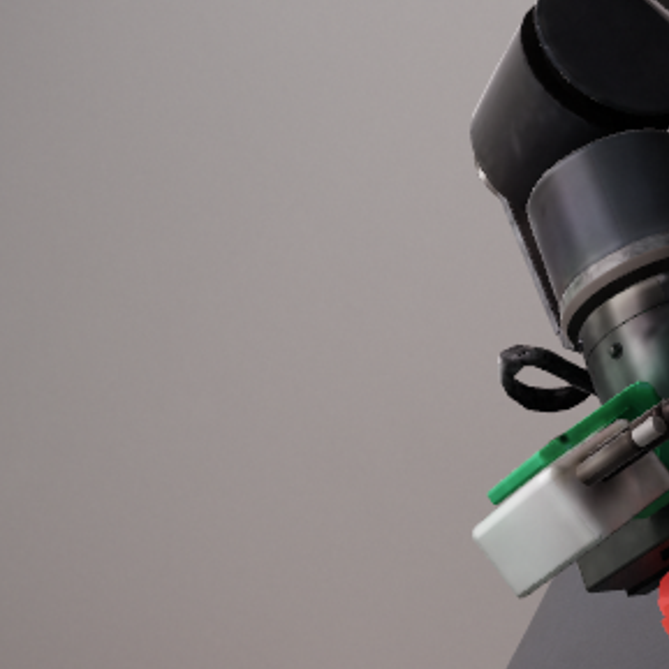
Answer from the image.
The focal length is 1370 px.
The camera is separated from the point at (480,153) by 0.49m.
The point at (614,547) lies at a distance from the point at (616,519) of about 0.07m.
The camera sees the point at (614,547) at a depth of 0.42m.
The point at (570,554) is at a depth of 0.35m.
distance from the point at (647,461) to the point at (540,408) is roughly 0.10m
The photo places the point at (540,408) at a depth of 0.47m.
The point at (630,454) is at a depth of 0.34m.
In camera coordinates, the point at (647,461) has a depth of 0.37m.
